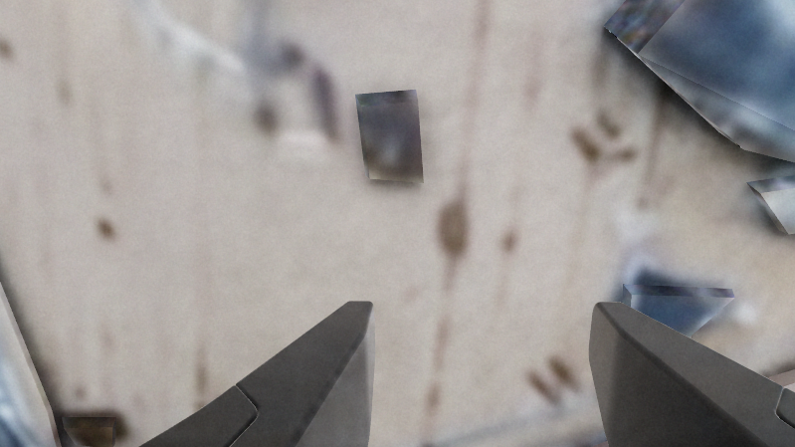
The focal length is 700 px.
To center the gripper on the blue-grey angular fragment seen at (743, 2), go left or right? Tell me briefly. Right, that's it.
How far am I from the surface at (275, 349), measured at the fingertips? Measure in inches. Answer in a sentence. The gap is 4.0 in.
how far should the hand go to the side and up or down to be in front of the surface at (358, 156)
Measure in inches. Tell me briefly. 1.0 in left and 0.3 in up, then it's aligned.
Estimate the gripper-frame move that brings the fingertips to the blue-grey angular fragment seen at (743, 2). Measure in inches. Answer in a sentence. The fingertips will meet the blue-grey angular fragment seen at (743, 2) after a gripper-frame move of 2.4 in right, 1.8 in up and 2.5 in forward.
